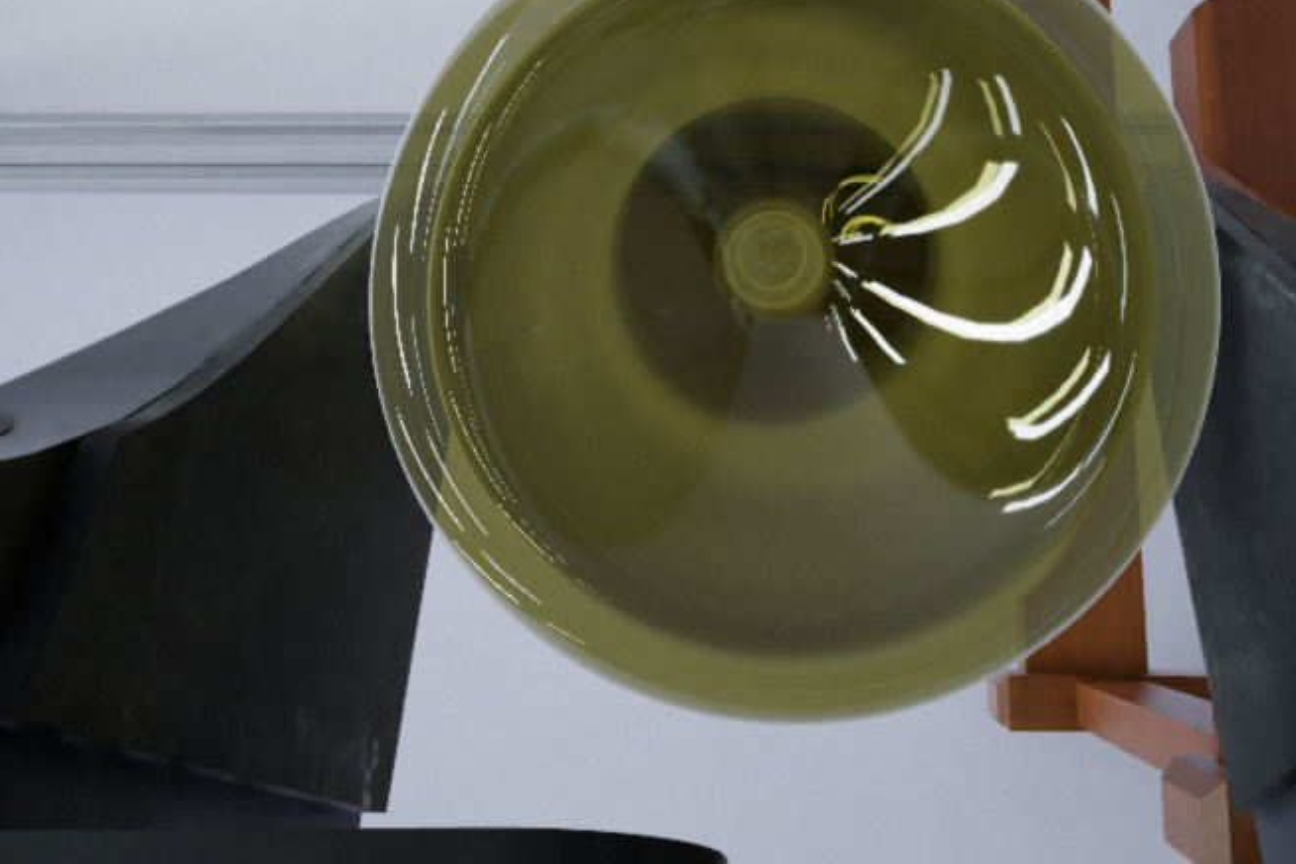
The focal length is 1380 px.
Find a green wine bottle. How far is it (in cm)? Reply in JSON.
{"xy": [904, 252], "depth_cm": 12.6}
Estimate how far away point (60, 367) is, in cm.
9.5
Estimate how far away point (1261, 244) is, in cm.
11.4
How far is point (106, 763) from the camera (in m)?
0.08
